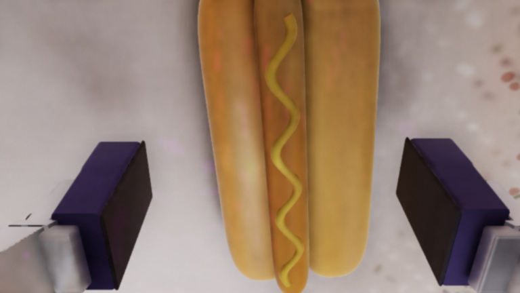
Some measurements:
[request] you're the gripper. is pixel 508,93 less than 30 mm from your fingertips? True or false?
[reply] false
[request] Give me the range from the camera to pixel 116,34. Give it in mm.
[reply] 120 mm
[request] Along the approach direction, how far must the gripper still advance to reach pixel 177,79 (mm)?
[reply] 19 mm
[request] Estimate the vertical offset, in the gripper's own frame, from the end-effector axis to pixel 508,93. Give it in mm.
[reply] 18 mm up
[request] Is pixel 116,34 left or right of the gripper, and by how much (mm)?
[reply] 44 mm to the left
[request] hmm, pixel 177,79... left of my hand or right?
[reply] left
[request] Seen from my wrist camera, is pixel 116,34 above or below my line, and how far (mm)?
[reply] 32 mm up
